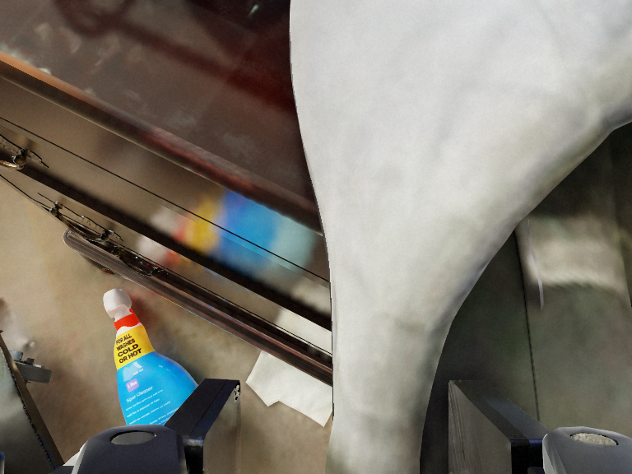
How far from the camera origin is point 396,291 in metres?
0.094

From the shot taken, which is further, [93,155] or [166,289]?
[166,289]

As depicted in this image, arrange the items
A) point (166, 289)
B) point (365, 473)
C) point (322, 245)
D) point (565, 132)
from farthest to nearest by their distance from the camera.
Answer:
1. point (166, 289)
2. point (322, 245)
3. point (365, 473)
4. point (565, 132)

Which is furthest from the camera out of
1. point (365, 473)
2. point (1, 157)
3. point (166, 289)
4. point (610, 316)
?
point (166, 289)

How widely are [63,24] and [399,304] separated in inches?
5.90

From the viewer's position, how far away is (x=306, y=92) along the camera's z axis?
135 mm

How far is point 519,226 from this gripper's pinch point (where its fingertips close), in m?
0.062

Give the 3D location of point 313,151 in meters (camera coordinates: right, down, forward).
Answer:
(0.000, -0.020, 0.132)

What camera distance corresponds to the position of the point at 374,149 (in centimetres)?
10.5

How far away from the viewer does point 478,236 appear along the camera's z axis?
87 mm

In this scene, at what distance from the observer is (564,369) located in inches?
4.91

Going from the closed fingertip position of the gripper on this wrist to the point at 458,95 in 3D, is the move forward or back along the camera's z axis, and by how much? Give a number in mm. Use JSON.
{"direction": "back", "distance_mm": 23}

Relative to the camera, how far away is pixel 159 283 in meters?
0.838

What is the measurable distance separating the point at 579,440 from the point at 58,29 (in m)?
0.183

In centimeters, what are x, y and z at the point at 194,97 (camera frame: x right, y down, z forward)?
(-3.7, -4.2, 17.2)

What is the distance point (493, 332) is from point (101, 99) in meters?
0.131

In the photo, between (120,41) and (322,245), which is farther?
(322,245)

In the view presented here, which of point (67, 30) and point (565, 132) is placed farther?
point (67, 30)

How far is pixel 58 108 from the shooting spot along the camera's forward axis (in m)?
0.241

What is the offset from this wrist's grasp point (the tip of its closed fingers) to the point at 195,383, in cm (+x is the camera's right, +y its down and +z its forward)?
(-19.0, 18.5, 74.6)

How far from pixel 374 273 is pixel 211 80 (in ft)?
0.331

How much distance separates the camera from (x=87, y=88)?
0.173 m

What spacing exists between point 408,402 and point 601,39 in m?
0.064

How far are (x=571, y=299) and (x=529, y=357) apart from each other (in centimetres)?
1.6

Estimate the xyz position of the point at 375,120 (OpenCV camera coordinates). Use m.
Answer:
(0.011, -0.022, 0.105)

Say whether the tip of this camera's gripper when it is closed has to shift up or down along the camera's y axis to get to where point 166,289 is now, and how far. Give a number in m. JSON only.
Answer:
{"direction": "down", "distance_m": 0.039}

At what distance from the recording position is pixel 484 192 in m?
0.084
